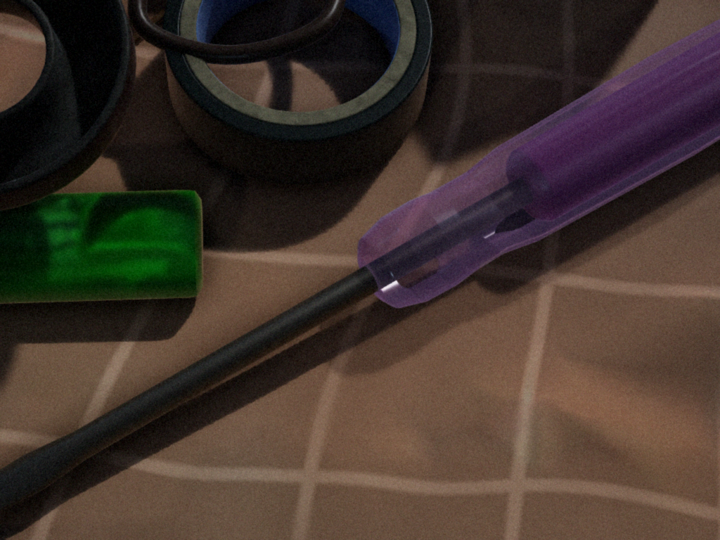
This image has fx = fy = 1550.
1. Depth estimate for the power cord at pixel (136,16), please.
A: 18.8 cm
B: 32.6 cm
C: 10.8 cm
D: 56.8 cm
B: 32.6 cm
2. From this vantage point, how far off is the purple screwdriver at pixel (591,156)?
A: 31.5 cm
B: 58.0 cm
A: 31.5 cm
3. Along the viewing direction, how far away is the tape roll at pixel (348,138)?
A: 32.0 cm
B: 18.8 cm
A: 32.0 cm
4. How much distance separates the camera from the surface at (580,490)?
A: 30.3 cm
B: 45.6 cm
A: 30.3 cm
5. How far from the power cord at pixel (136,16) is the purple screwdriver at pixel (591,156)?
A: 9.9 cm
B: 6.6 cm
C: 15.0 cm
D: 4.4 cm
A: 9.9 cm
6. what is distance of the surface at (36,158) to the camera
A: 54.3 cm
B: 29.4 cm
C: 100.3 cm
B: 29.4 cm
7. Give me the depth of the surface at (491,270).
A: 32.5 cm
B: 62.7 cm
A: 32.5 cm
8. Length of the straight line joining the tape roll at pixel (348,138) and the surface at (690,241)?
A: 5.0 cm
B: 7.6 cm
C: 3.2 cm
B: 7.6 cm
